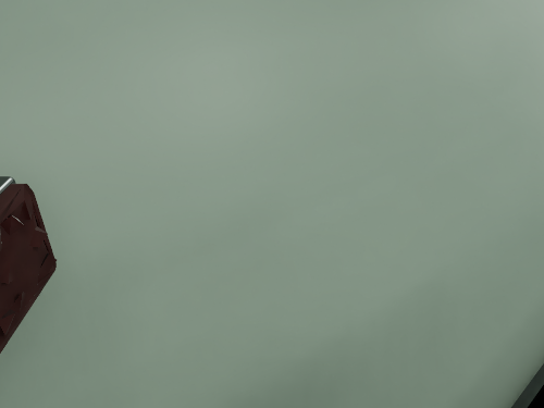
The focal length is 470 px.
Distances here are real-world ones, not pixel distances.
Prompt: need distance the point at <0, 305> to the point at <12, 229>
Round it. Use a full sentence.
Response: The straight-line distance between the point at <0, 305> and the point at <12, 229> is 1 cm.

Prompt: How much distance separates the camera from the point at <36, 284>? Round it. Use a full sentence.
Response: The distance between the lens and the point at <36, 284> is 8 cm.

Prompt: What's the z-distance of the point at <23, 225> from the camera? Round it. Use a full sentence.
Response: The range from the camera to the point at <23, 225> is 7 cm.

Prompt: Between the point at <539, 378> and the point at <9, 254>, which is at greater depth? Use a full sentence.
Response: Of the point at <539, 378> and the point at <9, 254>, the more distant from the viewpoint is the point at <539, 378>.

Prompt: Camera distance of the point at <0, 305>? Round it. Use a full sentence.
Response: From where the picture was taken, the point at <0, 305> is about 7 cm away.

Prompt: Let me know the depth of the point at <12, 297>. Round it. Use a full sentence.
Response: The photo places the point at <12, 297> at a depth of 7 cm.

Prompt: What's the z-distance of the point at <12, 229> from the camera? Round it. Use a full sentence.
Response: Looking through the camera, the point at <12, 229> is about 7 cm away.

